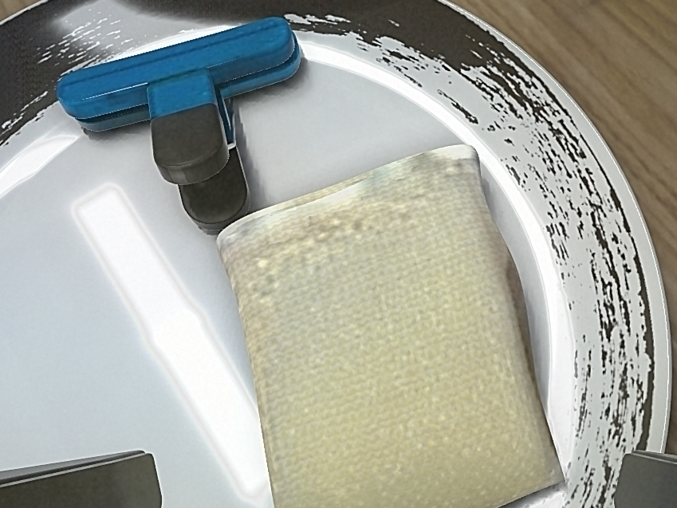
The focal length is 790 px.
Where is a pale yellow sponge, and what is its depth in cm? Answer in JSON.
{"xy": [387, 297], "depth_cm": 21.4}
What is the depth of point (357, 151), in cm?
26.1
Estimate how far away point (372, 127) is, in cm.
26.4
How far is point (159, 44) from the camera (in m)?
0.274
